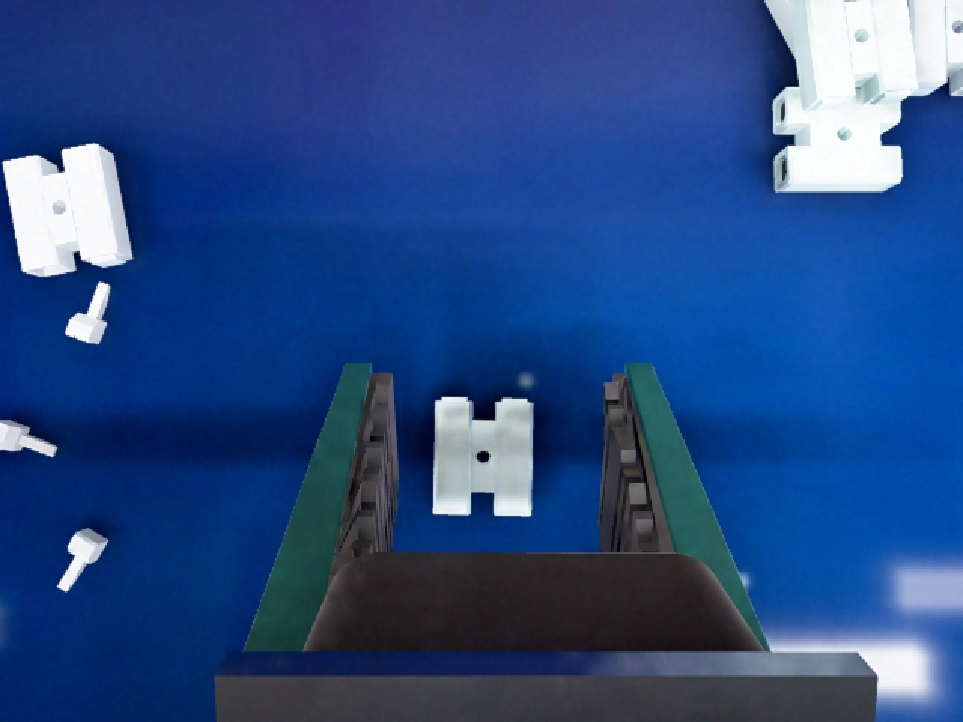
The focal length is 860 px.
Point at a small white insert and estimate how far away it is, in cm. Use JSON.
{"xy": [78, 330], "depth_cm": 15.5}
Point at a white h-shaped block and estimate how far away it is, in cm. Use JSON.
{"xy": [513, 436], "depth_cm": 15.2}
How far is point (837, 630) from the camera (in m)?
0.158
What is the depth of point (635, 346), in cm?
16.0
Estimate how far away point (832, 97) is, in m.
0.146
